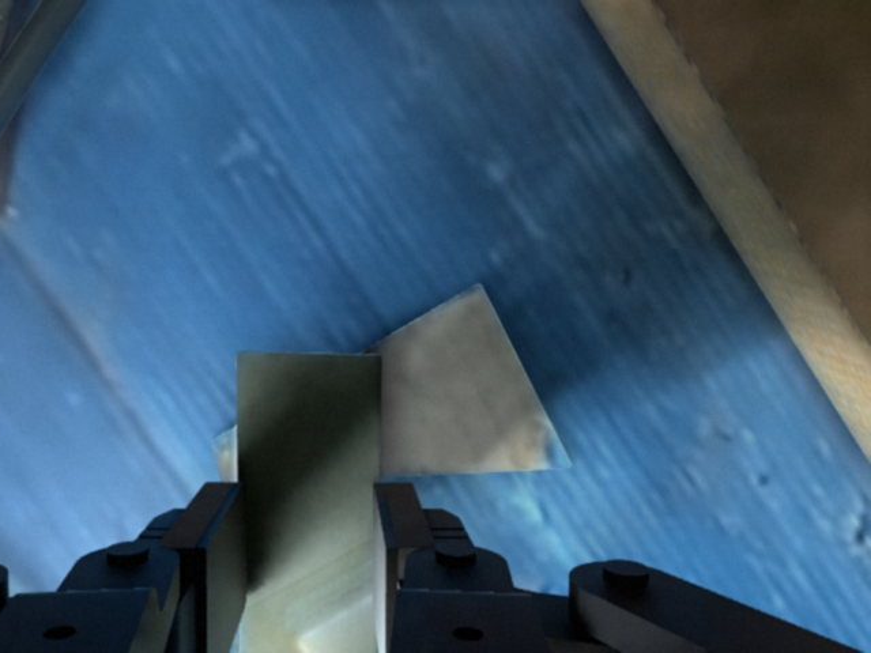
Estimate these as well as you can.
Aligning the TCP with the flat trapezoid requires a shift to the right.
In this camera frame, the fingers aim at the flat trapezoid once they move up.
